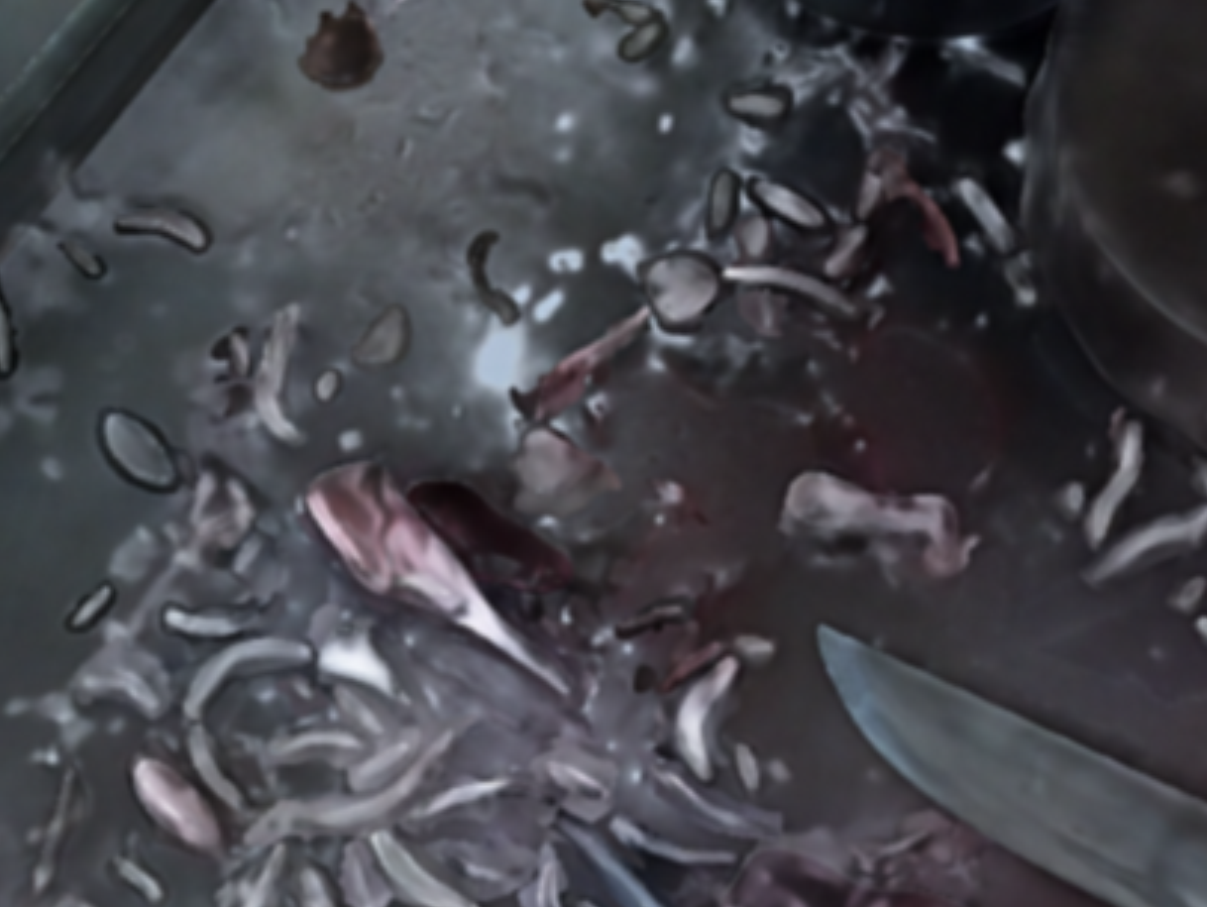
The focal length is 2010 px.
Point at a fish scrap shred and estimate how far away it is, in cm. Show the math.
Position in the image: (423, 813)
Edge pixels: (416, 802), (567, 794)
Apparent size = √((567 - 416)² + (802 - 794)²) = 151 px
Physical size ≈ 5.5 cm
Distance = focal length · physical size / apparent size = 2010 · 5.5 / 151 = 73.2 cm
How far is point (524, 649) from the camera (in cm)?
75.8
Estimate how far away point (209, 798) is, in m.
0.733
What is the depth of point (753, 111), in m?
0.910
